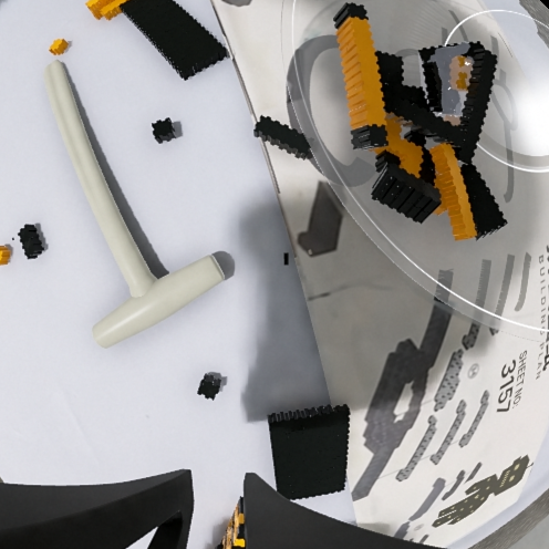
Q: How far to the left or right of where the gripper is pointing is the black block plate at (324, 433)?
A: right: 3.8 cm
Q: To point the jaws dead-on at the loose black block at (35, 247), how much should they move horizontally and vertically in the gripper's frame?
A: left: 7.5 cm and up: 7.8 cm
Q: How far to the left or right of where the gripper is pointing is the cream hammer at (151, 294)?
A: left: 2.2 cm
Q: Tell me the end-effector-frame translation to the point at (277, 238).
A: right: 1.8 cm, up: 7.9 cm and forward: 1.6 cm
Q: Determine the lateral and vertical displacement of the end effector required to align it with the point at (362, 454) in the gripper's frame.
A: right: 6.0 cm and down: 1.1 cm
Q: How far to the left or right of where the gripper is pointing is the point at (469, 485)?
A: right: 15.6 cm
